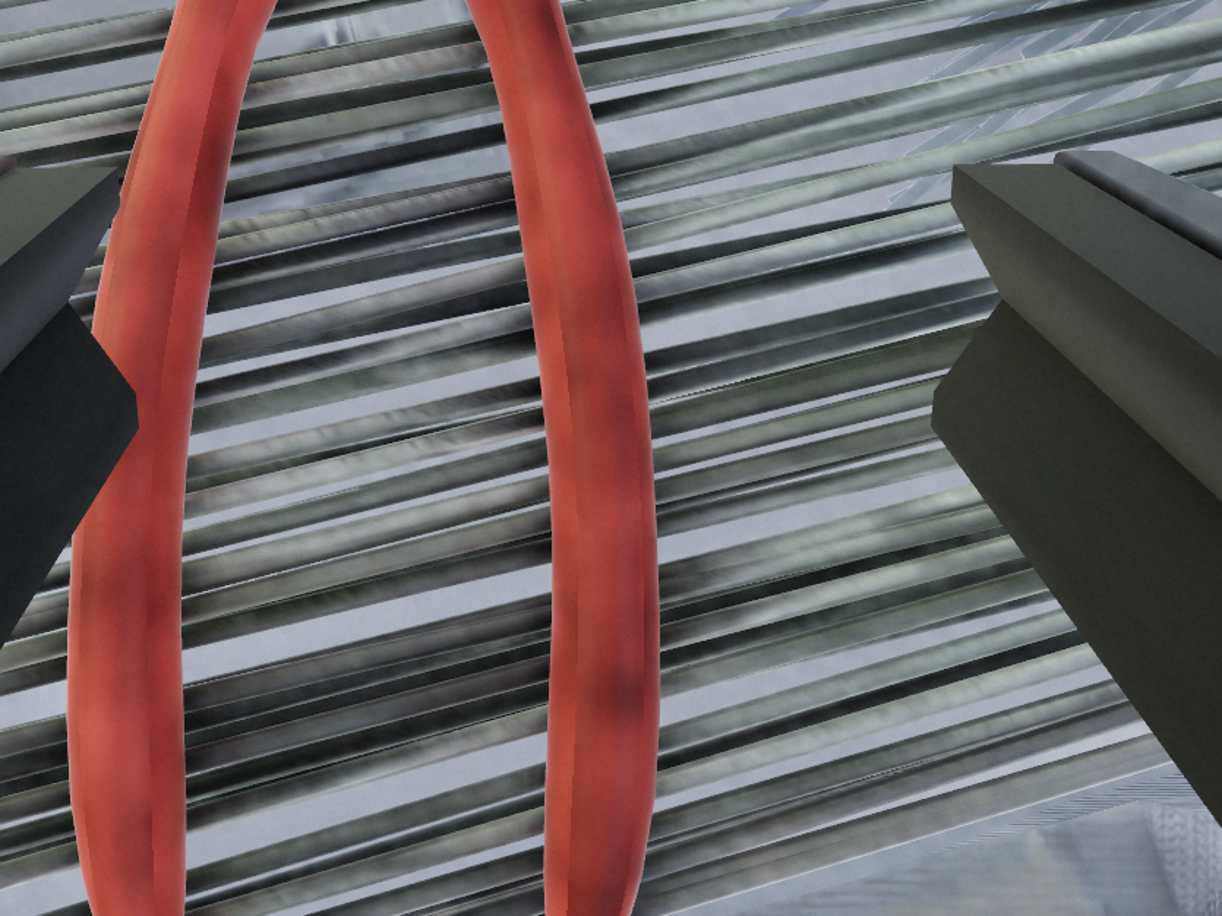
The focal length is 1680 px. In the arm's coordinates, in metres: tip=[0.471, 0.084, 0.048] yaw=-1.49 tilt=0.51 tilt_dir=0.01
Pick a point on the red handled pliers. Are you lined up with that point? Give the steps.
Red handled pliers: at (624, 727)
Spot straight below the gripper: (506, 419)
Offset right in the image ≈ 0.011 m
Offset up in the image ≈ -0.035 m
Image right, in the arm's axes = (cos(yaw), sin(yaw)) = (cos(-1.49), sin(-1.49)) = (0.081, -0.997)
Image up, in the arm's axes = (-sin(yaw), cos(yaw)) = (0.997, 0.081)
Move = offset right × image right + offset up × image up = 0.011 × (0.081, -0.997) + (-0.035) × (0.997, 0.081) = (-0.034, -0.014) m
Target = tip + move = (0.471, 0.084) + (-0.034, -0.014) = (0.437, 0.070) m
Length of the move = √((-0.034)² + (-0.014)²) = 0.037 m
Lined up (within 0.02 m)? 0.037 ≥ 0.02, so no
